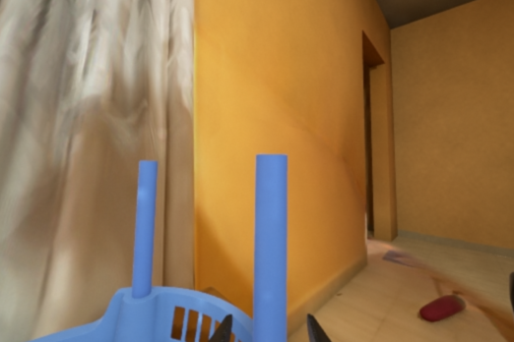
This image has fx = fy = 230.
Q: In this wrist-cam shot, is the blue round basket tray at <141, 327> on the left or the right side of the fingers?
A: left
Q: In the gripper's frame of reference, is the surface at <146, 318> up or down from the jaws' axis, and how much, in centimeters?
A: down 10.6
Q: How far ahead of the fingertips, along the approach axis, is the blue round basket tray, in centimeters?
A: 12.8
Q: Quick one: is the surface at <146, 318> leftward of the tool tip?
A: yes
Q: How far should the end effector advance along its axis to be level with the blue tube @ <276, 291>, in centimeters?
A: 0.8
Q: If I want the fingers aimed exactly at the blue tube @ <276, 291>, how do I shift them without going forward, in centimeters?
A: right 0.4, then up 1.0
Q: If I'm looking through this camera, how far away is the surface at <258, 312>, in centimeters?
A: 13.5
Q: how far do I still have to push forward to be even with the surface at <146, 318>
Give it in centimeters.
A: 13.2
